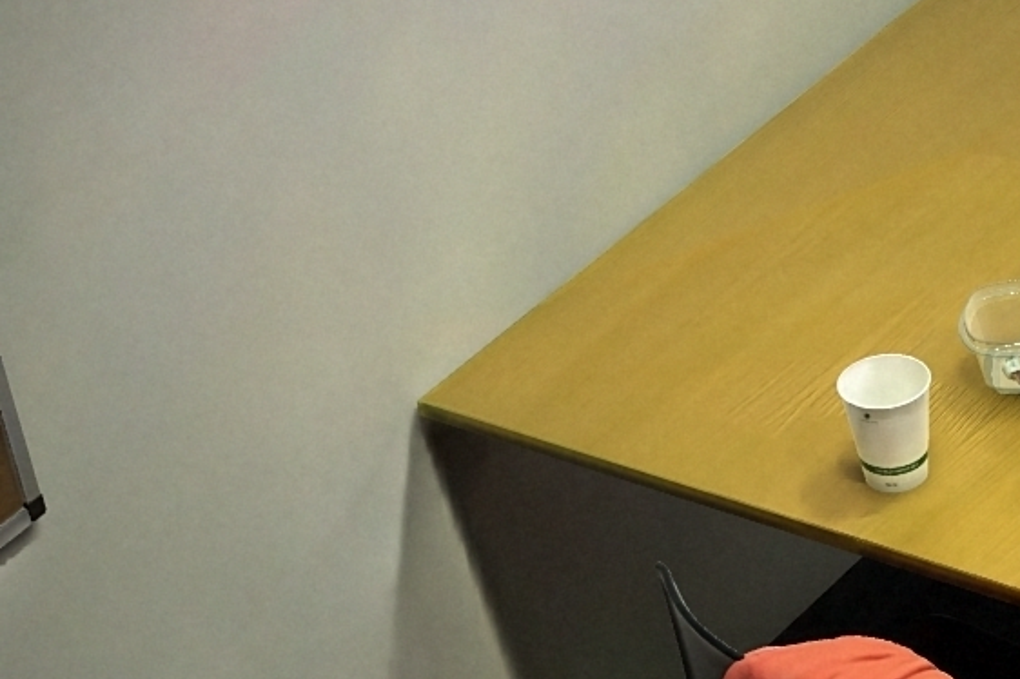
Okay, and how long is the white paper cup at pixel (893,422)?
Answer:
0.4 ft
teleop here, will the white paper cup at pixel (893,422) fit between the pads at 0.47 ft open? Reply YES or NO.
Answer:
YES
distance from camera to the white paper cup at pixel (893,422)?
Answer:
12.6 ft
